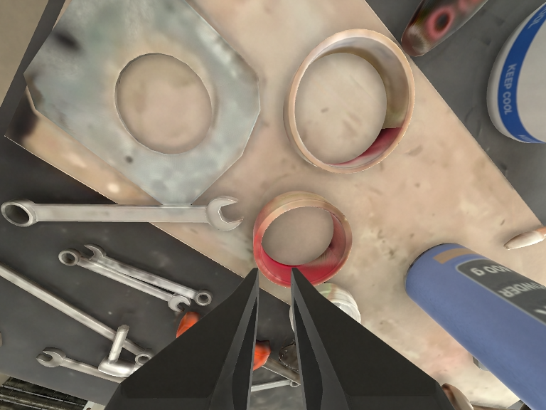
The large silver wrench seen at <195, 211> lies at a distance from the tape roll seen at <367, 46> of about 16.1cm.
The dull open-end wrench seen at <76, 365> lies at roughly 21.3cm from the camera.
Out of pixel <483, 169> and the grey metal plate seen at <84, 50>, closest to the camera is the grey metal plate seen at <84, 50>.
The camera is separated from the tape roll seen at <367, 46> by 12.9cm.
